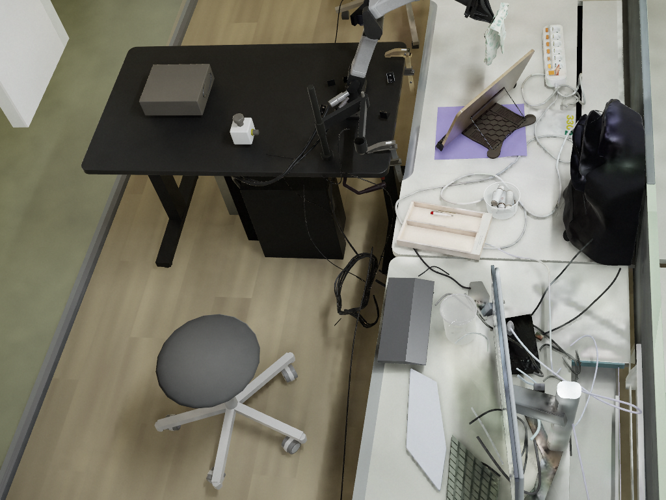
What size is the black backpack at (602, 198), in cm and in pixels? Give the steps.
Physical size ≈ 50.8 cm
Opposite edges: (593, 260), (617, 99)
Size in pixels = sqrt((617 - 593)^2 + (260 - 99)^2) = 163 px
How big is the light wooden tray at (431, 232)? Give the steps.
Physical size ≈ 28.5 cm
Opposite edges: (404, 221), (486, 237)
Size in pixels = sqrt((486 - 404)^2 + (237 - 221)^2) = 84 px
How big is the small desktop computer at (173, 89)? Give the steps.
Physical size ≈ 25.8 cm
Opposite edges: (143, 89), (210, 89)
Size in pixels = 210 - 143 = 67 px
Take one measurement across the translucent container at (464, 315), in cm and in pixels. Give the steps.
Physical size ≈ 10.2 cm
Opposite edges: (443, 321), (476, 312)
Size in pixels = sqrt((476 - 443)^2 + (321 - 312)^2) = 34 px
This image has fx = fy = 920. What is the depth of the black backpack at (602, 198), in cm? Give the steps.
Distance from the camera = focal length * physical size / size in pixels = 920 * 50.8 / 163 = 286.7 cm
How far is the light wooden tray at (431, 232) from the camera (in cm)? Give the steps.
Distance from the camera = focal length * physical size / size in pixels = 920 * 28.5 / 84 = 312.1 cm
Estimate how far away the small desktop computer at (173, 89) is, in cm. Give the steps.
Distance from the camera = focal length * physical size / size in pixels = 920 * 25.8 / 67 = 354.3 cm
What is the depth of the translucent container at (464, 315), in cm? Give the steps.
Distance from the camera = focal length * physical size / size in pixels = 920 * 10.2 / 34 = 276.0 cm
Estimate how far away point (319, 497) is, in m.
3.366
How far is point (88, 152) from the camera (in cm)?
355.7
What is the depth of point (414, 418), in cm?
268.9
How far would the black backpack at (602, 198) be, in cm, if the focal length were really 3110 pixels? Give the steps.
Distance from the camera = focal length * physical size / size in pixels = 3110 * 50.8 / 163 = 969.3 cm
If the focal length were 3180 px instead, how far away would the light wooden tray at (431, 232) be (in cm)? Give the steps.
Distance from the camera = focal length * physical size / size in pixels = 3180 * 28.5 / 84 = 1078.9 cm
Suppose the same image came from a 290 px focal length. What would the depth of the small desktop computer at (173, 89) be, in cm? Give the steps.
Distance from the camera = focal length * physical size / size in pixels = 290 * 25.8 / 67 = 111.7 cm
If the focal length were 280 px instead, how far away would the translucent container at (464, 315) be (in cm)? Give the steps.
Distance from the camera = focal length * physical size / size in pixels = 280 * 10.2 / 34 = 84.0 cm
